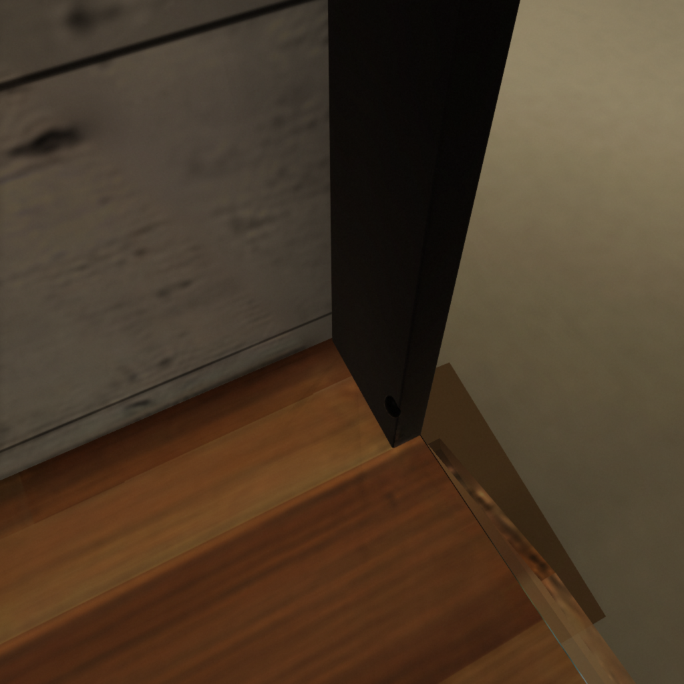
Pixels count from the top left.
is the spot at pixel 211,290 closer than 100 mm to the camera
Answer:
Nope.
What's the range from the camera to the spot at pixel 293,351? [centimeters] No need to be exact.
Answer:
23 cm.
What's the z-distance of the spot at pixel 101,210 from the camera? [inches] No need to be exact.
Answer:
6 in.
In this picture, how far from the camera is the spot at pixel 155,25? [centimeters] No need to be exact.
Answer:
12 cm.
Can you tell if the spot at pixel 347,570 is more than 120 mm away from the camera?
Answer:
Yep.
